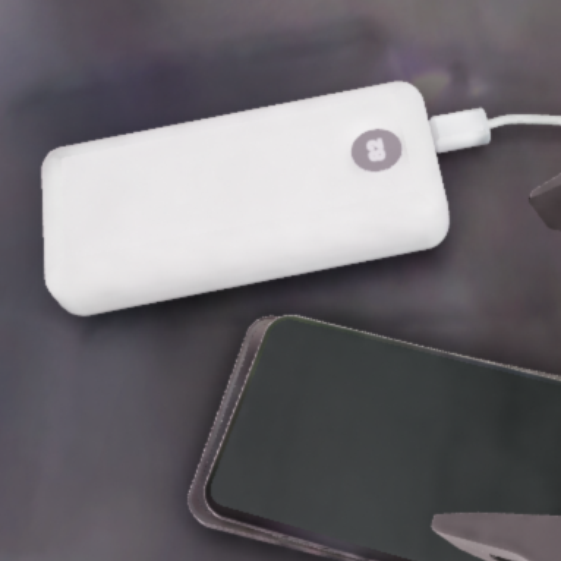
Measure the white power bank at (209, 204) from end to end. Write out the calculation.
True size ~ 14.6 cm
Edge pixels: (44, 237), (437, 160)
Apparent size = sqrt((437 - 44)**2 + (237 - 160)**2) = 400 px
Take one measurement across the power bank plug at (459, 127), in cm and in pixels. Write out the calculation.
True size ~ 1.4 cm
Edge pixels: (456, 113), (463, 147)
Apparent size = sqrt((463 - 456)**2 + (147 - 113)**2) = 35 px
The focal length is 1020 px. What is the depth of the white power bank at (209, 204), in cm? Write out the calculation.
Depth = focal length * true size / apparent size = 1020 * 14.6 / 400 = 37.2 cm
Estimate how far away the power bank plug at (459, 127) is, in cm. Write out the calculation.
Depth = focal length * true size / apparent size = 1020 * 1.4 / 35 = 40.8 cm
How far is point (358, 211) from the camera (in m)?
0.36
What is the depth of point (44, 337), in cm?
39.0
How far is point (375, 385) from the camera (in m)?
0.35
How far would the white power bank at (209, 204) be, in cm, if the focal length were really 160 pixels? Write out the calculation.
Depth = focal length * true size / apparent size = 160 * 14.6 / 400 = 5.8 cm
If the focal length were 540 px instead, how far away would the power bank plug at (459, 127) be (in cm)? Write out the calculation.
Depth = focal length * true size / apparent size = 540 * 1.4 / 35 = 21.6 cm
